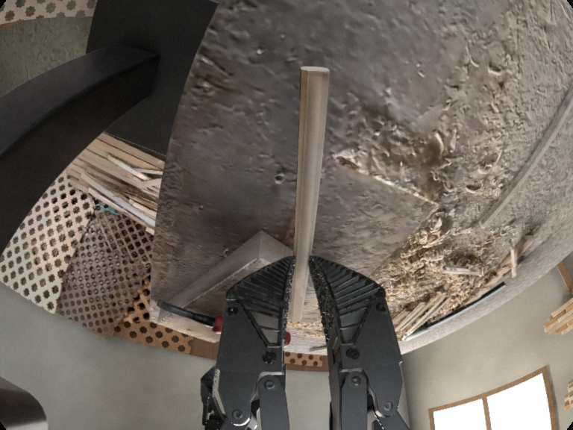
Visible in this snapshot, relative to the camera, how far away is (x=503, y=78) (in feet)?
0.360

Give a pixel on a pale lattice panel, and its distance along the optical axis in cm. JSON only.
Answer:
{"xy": [52, 216], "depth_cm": 92.6}

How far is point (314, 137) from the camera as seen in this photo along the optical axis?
85 mm

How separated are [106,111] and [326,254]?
22.25 inches

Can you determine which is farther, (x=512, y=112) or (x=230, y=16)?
(x=512, y=112)

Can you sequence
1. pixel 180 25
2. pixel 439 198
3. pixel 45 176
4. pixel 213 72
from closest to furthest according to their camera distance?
pixel 213 72 < pixel 439 198 < pixel 45 176 < pixel 180 25

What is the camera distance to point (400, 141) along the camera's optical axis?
0.522ft

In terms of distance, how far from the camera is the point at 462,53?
0.106 m

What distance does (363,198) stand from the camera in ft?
0.652

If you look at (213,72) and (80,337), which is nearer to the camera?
(213,72)

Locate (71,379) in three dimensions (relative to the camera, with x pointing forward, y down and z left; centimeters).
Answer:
(71.7, 88.1, 114.8)

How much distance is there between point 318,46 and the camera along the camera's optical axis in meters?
0.116

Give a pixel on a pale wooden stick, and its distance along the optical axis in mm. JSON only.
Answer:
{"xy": [304, 222], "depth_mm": 116}

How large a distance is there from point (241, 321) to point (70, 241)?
1.439 metres

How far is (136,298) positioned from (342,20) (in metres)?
1.469

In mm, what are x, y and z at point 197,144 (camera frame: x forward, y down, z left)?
(163, -51, 64)

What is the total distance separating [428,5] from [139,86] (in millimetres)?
710

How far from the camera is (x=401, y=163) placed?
17.2 cm

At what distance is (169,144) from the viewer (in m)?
0.162
